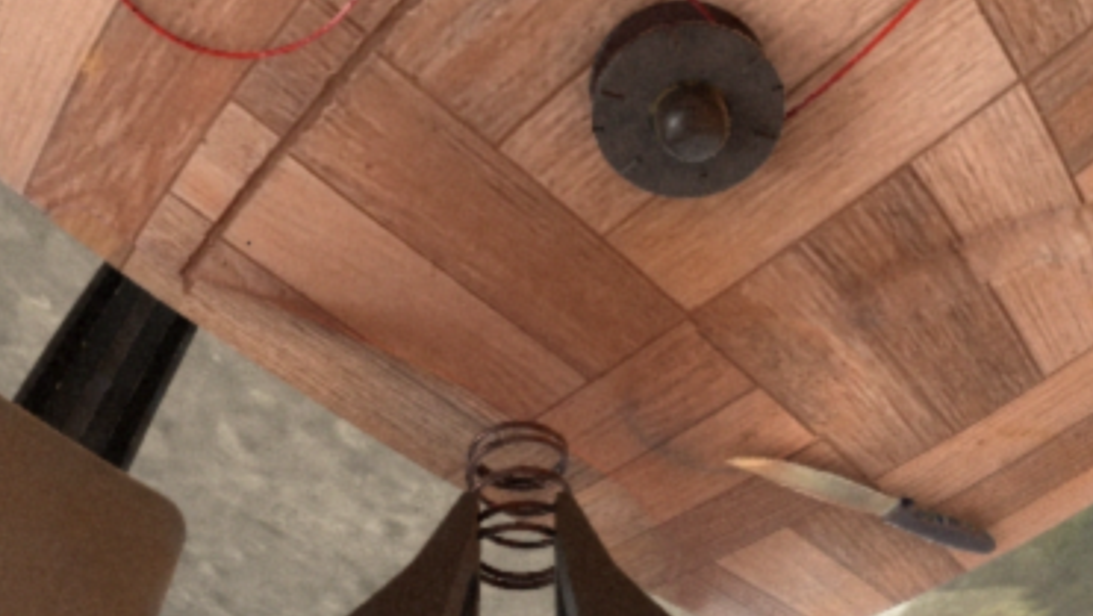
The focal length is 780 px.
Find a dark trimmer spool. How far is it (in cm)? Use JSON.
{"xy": [708, 104], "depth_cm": 19.9}
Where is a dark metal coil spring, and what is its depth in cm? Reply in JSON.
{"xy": [505, 481], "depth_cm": 16.8}
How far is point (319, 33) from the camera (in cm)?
22.1
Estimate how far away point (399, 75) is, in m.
0.232
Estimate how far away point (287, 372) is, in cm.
32.0
